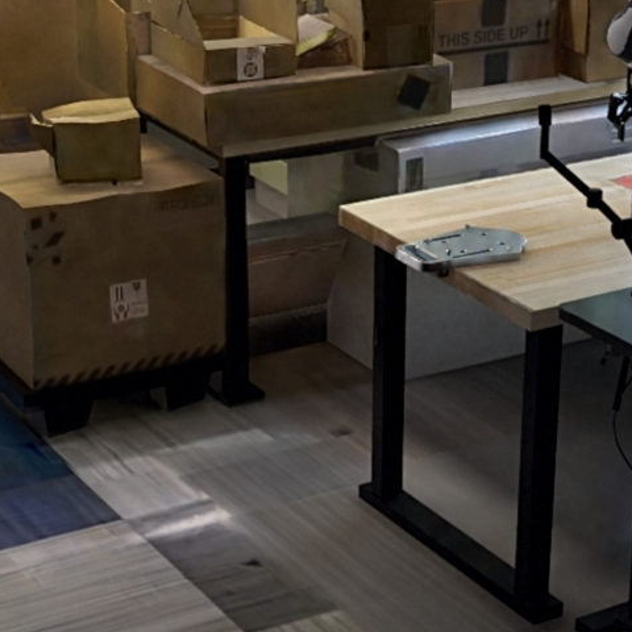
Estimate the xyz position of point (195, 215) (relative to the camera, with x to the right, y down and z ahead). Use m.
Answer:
(-0.304, -0.254, 5.085)

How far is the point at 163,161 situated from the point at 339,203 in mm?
547

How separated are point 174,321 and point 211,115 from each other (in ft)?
1.849

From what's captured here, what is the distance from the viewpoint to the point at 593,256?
421.6 centimetres

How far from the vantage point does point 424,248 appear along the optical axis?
4.197 metres

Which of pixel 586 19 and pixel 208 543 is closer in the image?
pixel 208 543

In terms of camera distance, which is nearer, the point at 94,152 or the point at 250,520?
the point at 250,520

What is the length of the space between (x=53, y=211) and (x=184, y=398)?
666mm

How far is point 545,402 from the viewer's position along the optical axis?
4.095m

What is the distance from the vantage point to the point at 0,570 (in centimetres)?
445.6

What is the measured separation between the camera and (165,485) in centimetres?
486.0

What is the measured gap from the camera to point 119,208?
4981 millimetres

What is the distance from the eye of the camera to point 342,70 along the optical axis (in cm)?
513.2

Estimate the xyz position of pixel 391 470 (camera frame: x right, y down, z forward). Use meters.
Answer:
(0.178, 0.363, 4.706)

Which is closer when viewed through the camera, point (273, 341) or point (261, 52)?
point (261, 52)

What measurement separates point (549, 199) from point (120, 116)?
3.724ft

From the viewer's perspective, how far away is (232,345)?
17.318 ft
